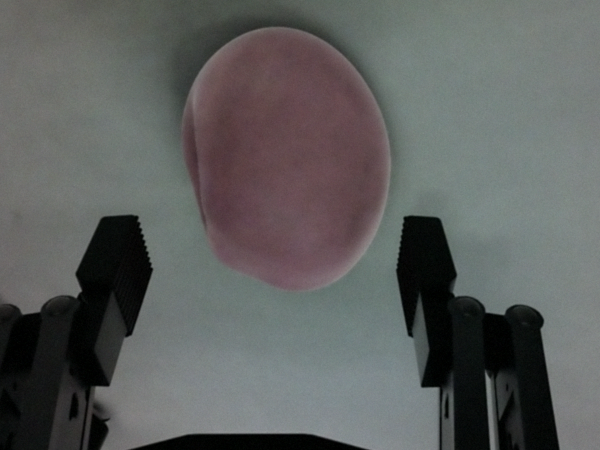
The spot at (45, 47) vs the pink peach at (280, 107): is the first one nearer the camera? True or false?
false
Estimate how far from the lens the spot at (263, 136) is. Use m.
0.120
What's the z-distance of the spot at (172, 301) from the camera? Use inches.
9.4
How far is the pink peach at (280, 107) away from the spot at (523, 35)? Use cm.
6.1
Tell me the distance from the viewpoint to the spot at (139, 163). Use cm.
19.3
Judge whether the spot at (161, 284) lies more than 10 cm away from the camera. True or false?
true
